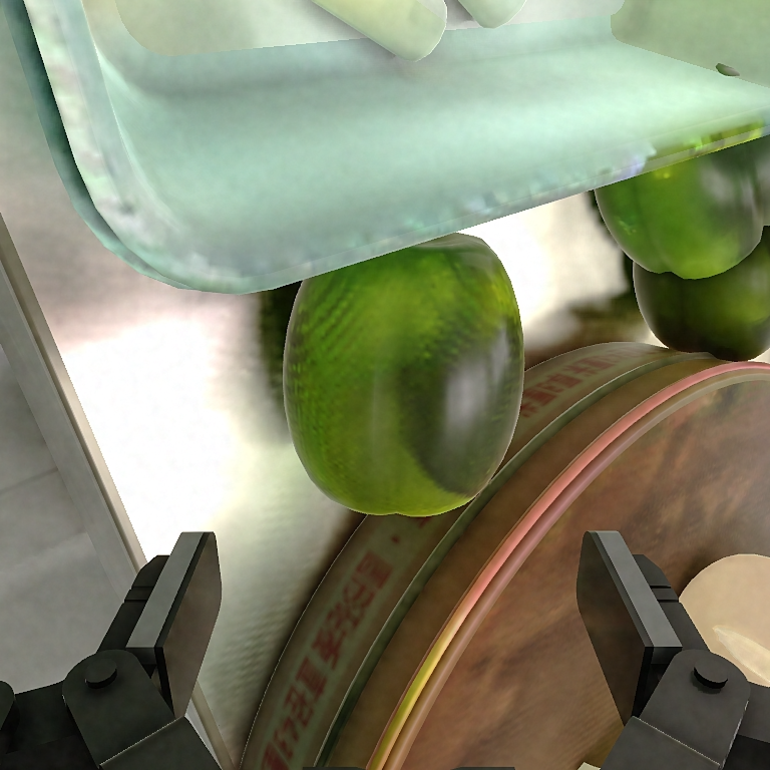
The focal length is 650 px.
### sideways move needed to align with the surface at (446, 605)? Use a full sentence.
For the fingers to line up with the surface at (446, 605), the hand should shift 0.020 meters right.

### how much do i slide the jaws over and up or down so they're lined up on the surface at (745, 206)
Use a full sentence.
In the plane at right angles to the fingers, the tool must move to align with the surface at (745, 206) by 0.160 meters right and 0.058 meters up.

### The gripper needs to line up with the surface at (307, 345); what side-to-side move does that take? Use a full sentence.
Centering the tool tip on the surface at (307, 345) calls for a sideways translation of 0.028 meters left.

